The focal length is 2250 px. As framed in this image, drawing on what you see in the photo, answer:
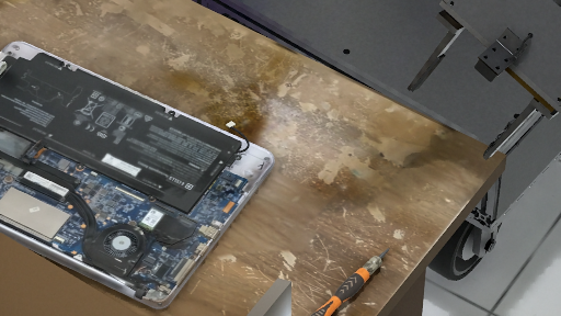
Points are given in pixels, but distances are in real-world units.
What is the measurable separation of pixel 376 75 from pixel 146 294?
2.512 ft

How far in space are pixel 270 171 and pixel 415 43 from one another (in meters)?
0.654

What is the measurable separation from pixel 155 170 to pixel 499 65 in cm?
38.9

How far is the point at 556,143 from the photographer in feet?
9.911

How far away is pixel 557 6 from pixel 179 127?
44.1 centimetres

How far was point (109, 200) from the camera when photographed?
233.8 cm

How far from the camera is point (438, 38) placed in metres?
2.983

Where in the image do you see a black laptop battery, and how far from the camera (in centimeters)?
(104, 121), 240.5 centimeters

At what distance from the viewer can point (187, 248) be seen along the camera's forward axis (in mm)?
2297

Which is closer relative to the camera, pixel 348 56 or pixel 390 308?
pixel 390 308

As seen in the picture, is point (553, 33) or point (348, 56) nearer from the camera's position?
point (553, 33)

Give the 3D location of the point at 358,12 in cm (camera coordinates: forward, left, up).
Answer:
(301.4, -10.5, 19.5)

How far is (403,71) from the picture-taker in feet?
9.663

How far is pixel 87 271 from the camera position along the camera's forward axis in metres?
2.277

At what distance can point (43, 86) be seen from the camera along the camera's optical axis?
2437 millimetres

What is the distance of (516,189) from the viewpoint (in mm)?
2980

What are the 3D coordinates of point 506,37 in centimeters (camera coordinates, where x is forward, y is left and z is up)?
(223.5, -22.5, 11.9)
